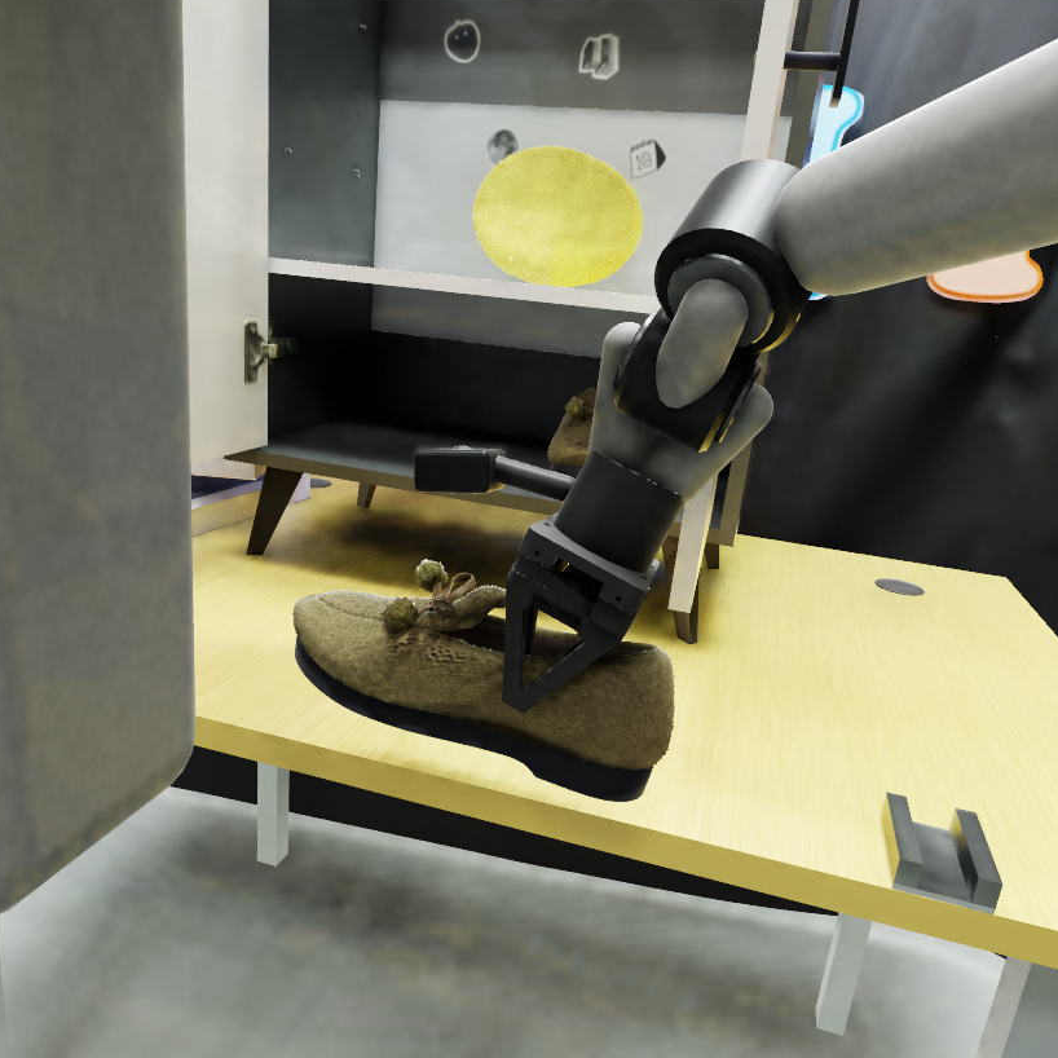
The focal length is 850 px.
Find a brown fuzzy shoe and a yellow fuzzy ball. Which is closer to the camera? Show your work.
Brown fuzzy shoe: pixel (627, 719), depth ~ 46.0 cm
Yellow fuzzy ball: pixel (571, 237), depth ~ 87.8 cm
Depths: 46.0 < 87.8
Closer to the camera: brown fuzzy shoe
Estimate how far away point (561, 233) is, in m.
0.87
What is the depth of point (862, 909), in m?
0.52
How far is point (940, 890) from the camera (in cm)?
50.6
